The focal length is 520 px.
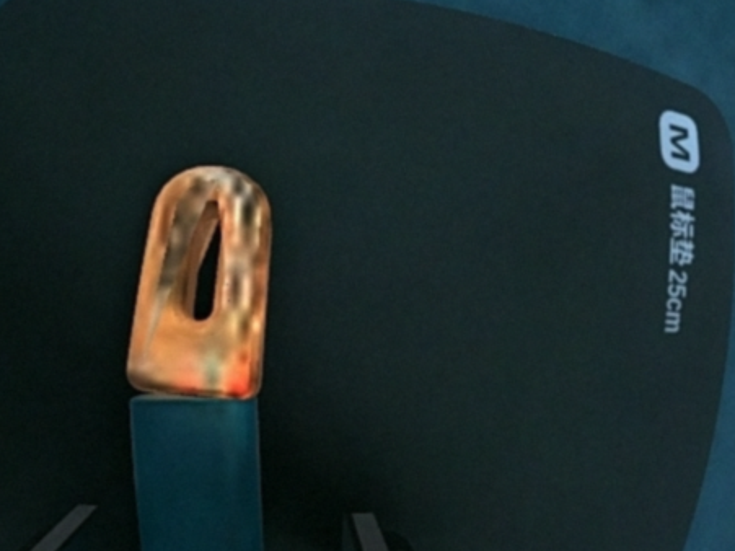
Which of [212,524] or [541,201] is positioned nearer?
[212,524]

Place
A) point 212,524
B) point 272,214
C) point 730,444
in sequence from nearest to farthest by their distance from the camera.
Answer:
1. point 212,524
2. point 272,214
3. point 730,444

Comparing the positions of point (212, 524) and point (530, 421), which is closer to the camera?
point (212, 524)

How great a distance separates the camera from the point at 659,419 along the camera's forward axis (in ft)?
0.460

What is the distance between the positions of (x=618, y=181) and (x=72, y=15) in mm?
164

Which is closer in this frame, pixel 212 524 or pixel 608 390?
pixel 212 524

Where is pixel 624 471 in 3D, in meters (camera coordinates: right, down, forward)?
(0.079, 0.056, 0.138)

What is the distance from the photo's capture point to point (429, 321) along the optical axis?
0.430ft

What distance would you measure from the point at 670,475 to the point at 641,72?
12.6 cm

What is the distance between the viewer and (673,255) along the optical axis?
0.470 feet

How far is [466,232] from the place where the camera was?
0.438ft

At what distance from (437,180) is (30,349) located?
11.6 centimetres

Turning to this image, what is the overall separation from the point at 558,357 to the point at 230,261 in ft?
0.294

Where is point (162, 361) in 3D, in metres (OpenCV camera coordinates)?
(-0.041, 0.017, 0.098)

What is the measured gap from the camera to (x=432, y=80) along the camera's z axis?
0.135 metres

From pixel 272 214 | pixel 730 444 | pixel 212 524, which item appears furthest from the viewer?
pixel 730 444

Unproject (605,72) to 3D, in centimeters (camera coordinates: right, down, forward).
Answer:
(7.4, -6.2, 14.3)

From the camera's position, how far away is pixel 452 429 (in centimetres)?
13.1

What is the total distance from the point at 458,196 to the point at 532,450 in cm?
7.1

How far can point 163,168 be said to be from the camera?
12.3 centimetres

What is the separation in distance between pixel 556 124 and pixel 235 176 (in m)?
0.090

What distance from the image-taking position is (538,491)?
134 mm

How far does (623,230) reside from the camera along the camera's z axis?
0.462 ft
